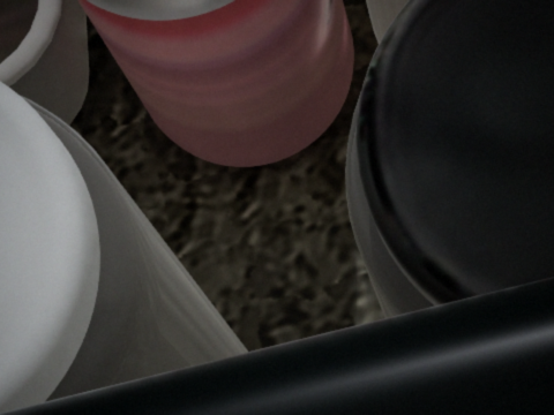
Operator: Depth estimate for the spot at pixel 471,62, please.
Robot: The depth is 40.6 cm.
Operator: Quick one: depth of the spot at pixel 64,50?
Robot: Roughly 55.4 cm.
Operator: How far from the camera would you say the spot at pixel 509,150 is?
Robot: The spot at pixel 509,150 sits about 40.0 cm away.
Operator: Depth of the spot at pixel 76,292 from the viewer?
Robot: Close to 34.9 cm.
